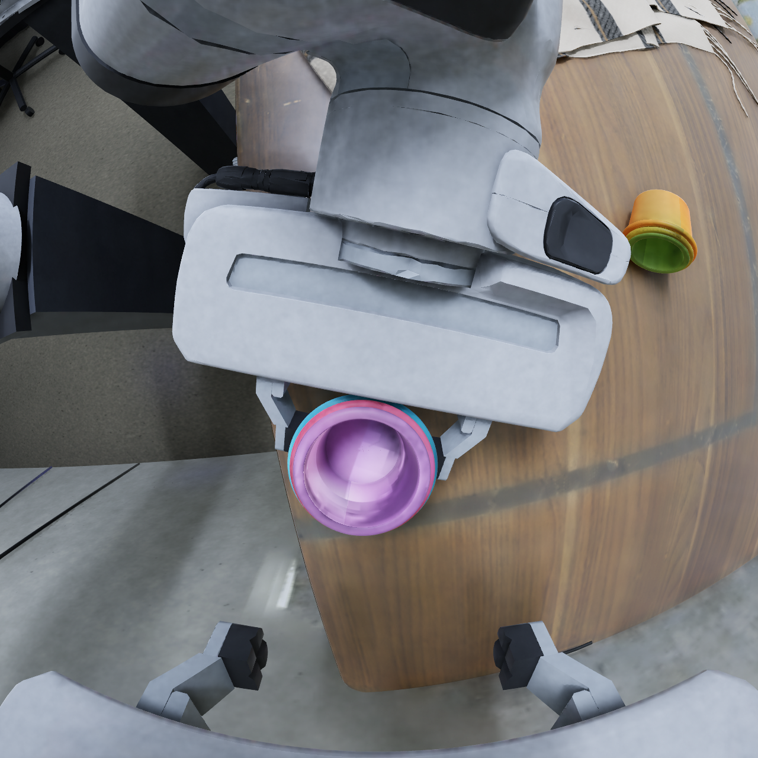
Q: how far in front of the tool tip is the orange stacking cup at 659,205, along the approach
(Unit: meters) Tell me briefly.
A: 0.126 m forward.
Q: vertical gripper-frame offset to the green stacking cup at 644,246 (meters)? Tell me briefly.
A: You need 0.163 m up.
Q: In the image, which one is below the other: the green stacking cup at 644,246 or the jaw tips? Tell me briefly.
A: In the image, the jaw tips are below the green stacking cup at 644,246.
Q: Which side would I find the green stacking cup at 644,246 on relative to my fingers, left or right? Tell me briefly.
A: Right for the green stacking cup at 644,246.
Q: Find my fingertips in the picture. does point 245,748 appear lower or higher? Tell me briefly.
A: Point 245,748 is lower in the picture.
